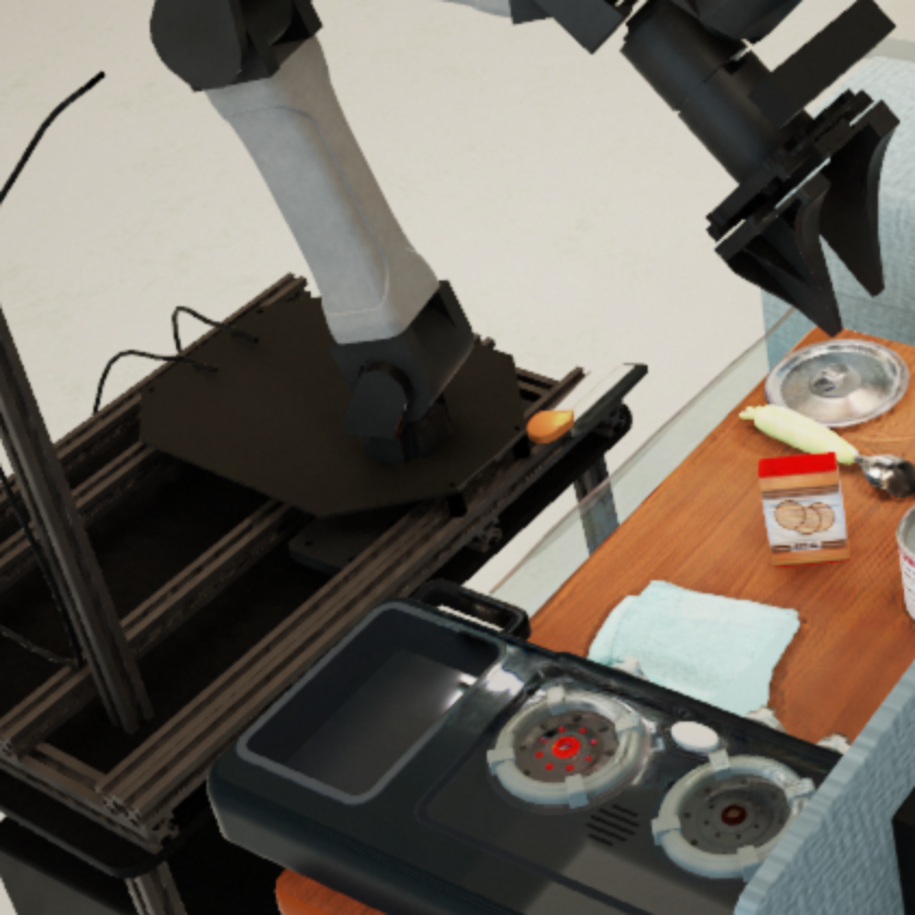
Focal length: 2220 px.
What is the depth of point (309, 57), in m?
1.38
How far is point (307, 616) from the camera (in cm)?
142.6
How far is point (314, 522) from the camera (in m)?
1.51
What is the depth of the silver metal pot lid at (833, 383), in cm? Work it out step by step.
Actual size ≈ 10.1 cm
Edge pixels: (765, 383), (908, 383)
Apparent size = 908 − 765 = 143 px
Depth = focal length × actual size ÷ apparent size = 2220 × 10.1 ÷ 143 = 156.8 cm
